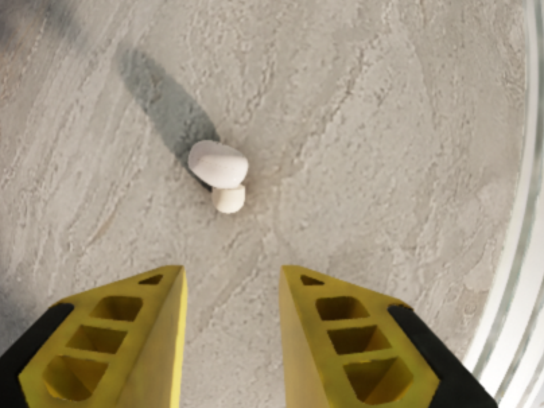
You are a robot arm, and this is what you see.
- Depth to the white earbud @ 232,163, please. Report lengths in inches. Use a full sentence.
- The white earbud @ 232,163 has a depth from the camera of 4.4 in.
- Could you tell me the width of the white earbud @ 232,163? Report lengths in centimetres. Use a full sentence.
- The width of the white earbud @ 232,163 is 1.6 cm.
